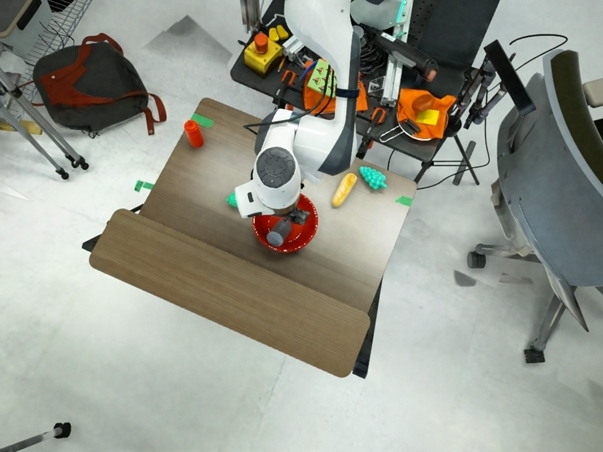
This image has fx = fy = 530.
From the viewpoint of this photo, the yellow toy cheese slice at <433, 116> is one hundred forty-two centimetres away.
The distance between the camera and the black cylindrical handle at <403, 50> comes out to one hundred forty centimetres.
Ranking the coiled black cable at <362, 56> and pixel <73, 85> by depth, the farther comes out as pixel <73, 85>.
Of the yellow emergency stop box at <261, 57> and pixel <181, 264>, the one sitting further away is the yellow emergency stop box at <261, 57>.
The picture puts the grey cylinder at <280, 236> at a depth of one hundred twenty-seven centimetres.
The depth of pixel <109, 117> is two hundred thirteen centimetres.
Along the camera's viewing axis, pixel <554, 134> is one hundred twenty-four centimetres out.
The camera sees pixel <352, 367> at a depth of one hundred thirteen centimetres.
